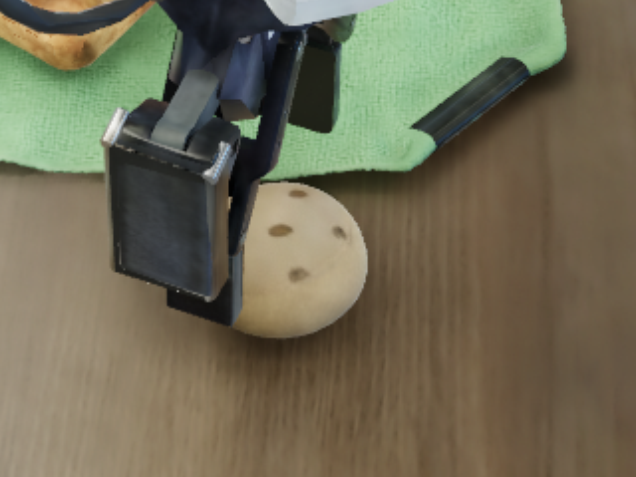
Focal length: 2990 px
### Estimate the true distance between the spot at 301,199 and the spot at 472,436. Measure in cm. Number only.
9.1

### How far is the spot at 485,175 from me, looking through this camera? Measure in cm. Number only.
97.0

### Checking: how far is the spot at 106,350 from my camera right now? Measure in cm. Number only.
92.2

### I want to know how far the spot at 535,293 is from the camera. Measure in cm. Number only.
94.0

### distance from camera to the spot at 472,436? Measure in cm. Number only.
90.5

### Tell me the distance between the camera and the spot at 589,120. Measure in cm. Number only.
98.6

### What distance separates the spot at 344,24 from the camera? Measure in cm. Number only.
87.1

